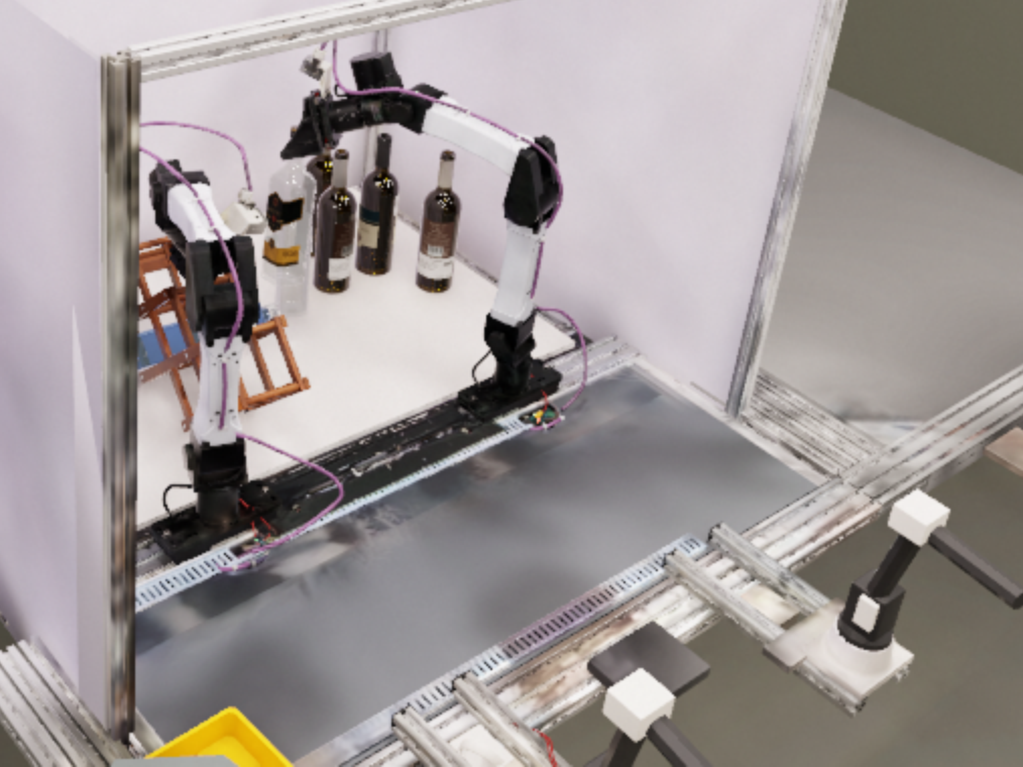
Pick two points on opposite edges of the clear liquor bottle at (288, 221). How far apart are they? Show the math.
True span: about 22.6 cm
Edge pixels: (282, 286), (295, 157)
Span in the image = sqrt((295 - 282)^2 + (286 - 157)^2) = 130 px
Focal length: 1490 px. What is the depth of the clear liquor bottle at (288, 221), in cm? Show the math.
Distance = focal length * true span / span in the image = 1490 * 22.6 / 130 = 259.0 cm
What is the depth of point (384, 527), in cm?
228.5
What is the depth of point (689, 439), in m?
2.560
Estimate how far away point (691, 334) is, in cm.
268.6
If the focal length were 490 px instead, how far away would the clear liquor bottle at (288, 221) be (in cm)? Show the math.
Distance = focal length * true span / span in the image = 490 * 22.6 / 130 = 85.2 cm
